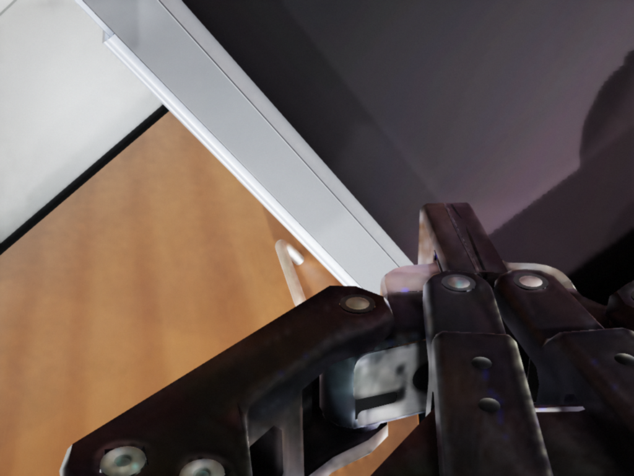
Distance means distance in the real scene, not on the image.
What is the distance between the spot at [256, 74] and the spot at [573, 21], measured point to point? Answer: approximately 15.0 cm
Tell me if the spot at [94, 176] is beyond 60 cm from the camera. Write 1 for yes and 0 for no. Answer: 1
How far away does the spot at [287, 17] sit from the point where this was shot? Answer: approximately 31.0 cm
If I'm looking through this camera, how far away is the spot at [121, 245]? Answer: approximately 84.4 cm
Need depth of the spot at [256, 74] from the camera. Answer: approximately 32.0 cm
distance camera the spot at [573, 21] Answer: approximately 34.2 cm
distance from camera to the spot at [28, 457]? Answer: approximately 67.3 cm
